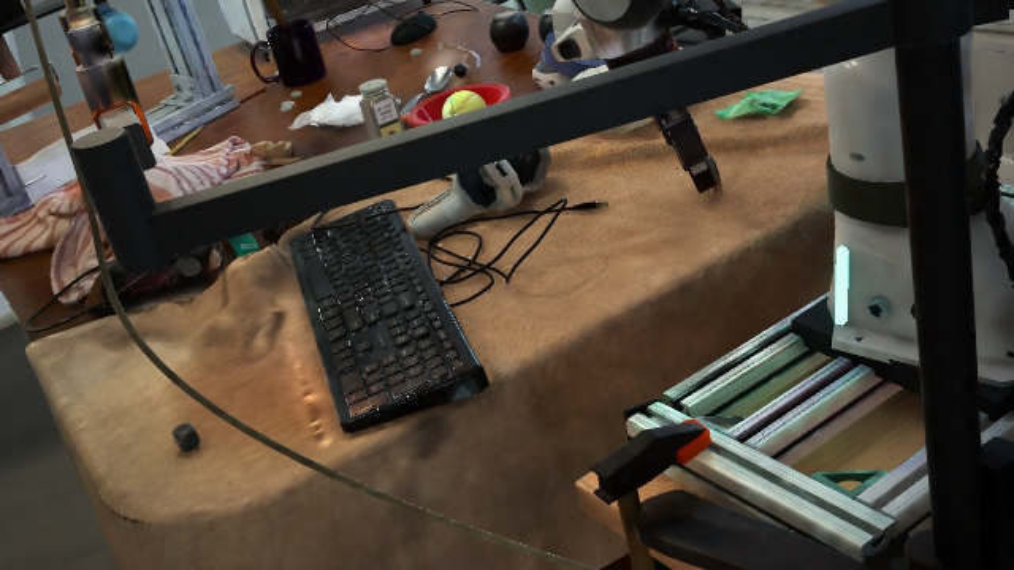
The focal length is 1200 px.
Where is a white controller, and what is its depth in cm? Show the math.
Pixel: (458, 208)
Endpoints: (410, 215), (518, 178)
Size in pixels = √((518 - 410)² + (215 - 178)²) = 114 px
Real size ≈ 13.9 cm
Distance from the camera = focal length · real size / size in pixels = 1200 · 13.9 / 114 = 146.3 cm
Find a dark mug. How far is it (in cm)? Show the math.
Pixel: (301, 41)
Endpoints: (252, 67), (319, 46)
Size in pixels = √((319 - 252)² + (67 - 46)²) = 70 px
Real size ≈ 12.4 cm
Distance from the camera = focal length · real size / size in pixels = 1200 · 12.4 / 70 = 212.6 cm
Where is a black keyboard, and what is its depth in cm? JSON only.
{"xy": [377, 285], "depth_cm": 128.4}
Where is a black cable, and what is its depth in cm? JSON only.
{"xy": [507, 281], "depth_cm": 124.6}
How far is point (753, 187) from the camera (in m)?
1.335
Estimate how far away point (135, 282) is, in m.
1.377
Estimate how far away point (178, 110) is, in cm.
197.8
